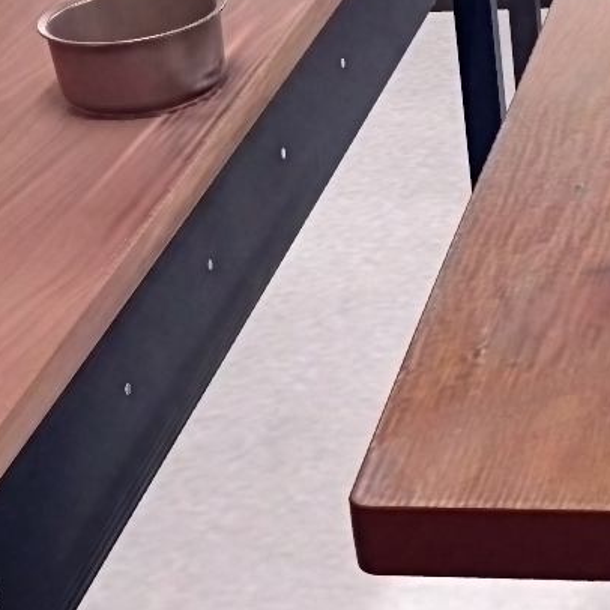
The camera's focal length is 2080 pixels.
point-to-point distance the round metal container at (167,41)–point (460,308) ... 31 centimetres
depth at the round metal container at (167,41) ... 135 centimetres
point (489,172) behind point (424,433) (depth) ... 29 centimetres
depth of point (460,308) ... 116 centimetres
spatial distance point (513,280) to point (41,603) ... 32 centimetres
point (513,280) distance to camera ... 118 centimetres
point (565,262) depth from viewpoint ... 119 centimetres
